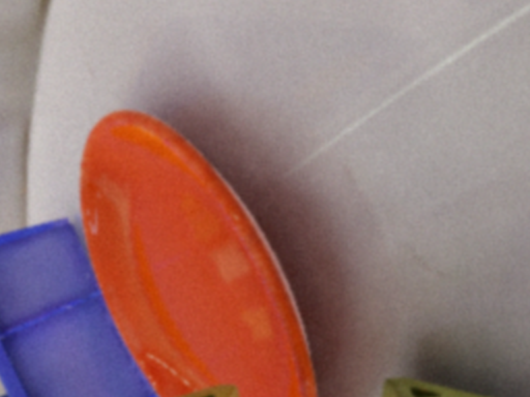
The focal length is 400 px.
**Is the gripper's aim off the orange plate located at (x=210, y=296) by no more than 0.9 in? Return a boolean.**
false

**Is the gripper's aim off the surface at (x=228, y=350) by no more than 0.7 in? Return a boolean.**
false

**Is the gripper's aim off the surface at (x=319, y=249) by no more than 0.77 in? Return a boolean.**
false

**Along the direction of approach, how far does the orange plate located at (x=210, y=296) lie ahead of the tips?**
2.0 in

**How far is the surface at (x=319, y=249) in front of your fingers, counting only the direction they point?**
0.9 in

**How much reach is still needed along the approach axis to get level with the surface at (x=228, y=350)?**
1.8 in

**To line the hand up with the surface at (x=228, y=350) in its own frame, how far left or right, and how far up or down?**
1.1 in to the left, 0.9 in down

